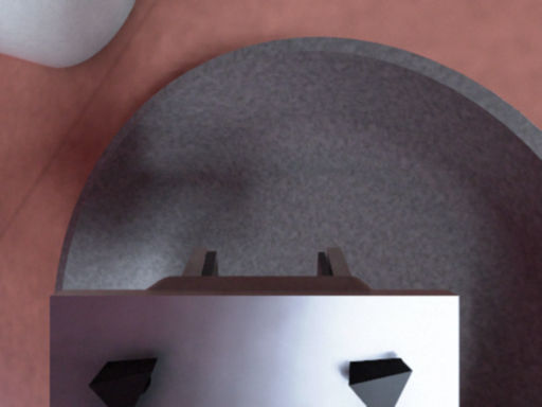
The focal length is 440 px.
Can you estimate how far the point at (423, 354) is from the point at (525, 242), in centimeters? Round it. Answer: 21cm
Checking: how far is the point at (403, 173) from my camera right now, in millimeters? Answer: 245mm
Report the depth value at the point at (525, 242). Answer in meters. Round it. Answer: 0.20m
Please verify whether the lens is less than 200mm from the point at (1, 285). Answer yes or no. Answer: no
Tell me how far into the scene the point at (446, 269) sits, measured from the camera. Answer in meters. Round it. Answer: 0.24m
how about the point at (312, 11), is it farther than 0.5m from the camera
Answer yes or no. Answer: no
